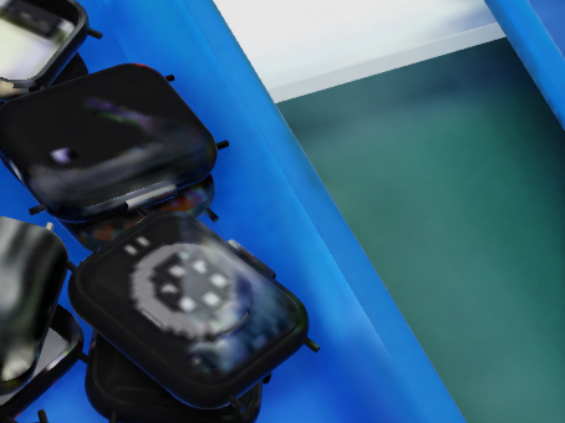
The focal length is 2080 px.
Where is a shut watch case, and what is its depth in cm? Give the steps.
Position in the image: (196, 337)
Edges: (112, 239), (269, 372)
Apparent span = √((269 − 112)² + (372 − 239)²) = 206 px
Real span ≈ 4.3 cm
Distance = focal length × real span / apparent span = 2080 × 4.3 / 206 = 43.4 cm
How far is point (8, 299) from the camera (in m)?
0.41
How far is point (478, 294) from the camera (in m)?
0.47
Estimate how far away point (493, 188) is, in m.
0.50
